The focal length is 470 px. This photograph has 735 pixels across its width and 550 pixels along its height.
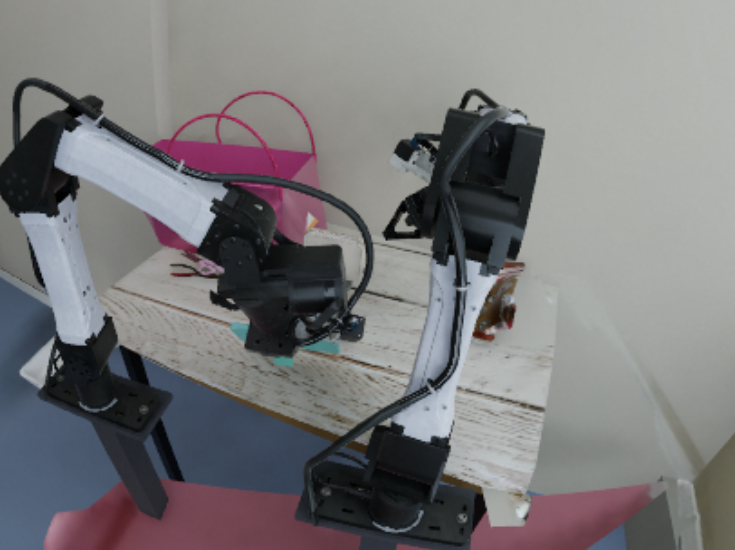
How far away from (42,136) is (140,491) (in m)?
0.691

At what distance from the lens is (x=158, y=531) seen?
0.802 meters

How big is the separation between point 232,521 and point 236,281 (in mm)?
653

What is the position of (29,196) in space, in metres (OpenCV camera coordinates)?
(-0.348, -0.084, 0.389)

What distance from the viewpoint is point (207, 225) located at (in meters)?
0.428

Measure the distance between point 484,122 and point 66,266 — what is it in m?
0.471

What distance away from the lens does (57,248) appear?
448 mm

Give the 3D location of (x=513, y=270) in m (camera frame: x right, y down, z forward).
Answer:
(0.327, -0.011, 1.013)

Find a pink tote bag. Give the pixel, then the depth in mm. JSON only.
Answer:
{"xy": [295, 167], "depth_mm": 1080}

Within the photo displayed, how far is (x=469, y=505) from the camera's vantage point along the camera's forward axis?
1.773 ft

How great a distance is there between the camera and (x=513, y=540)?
86.1cm

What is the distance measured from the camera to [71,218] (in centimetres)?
46.0

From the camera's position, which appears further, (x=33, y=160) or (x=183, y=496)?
(x=183, y=496)

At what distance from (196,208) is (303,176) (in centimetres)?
58.5

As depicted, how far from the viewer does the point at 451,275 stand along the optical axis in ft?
1.349

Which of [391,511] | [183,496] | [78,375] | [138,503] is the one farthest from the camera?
[183,496]

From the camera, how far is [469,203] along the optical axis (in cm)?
39.1

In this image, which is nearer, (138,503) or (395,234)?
(395,234)
